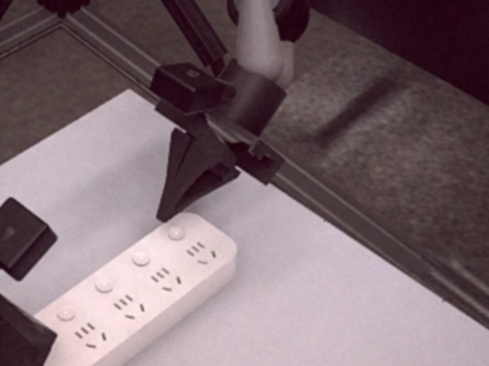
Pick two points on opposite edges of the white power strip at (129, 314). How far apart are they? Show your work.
Real span ≈ 7.3 cm
Opposite edges: (96, 272), (151, 343)
Span in the image = sqrt((151 - 96)^2 + (343 - 272)^2) = 90 px
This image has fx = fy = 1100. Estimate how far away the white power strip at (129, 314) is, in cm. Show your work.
Distance = focal length * real span / span in the image = 1100 * 7.3 / 90 = 89.2 cm
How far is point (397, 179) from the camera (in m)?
1.954
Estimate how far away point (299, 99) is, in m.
2.108
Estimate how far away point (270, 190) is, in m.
1.013
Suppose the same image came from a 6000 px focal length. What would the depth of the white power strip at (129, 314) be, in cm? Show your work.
Distance = focal length * real span / span in the image = 6000 * 7.3 / 90 = 486.7 cm
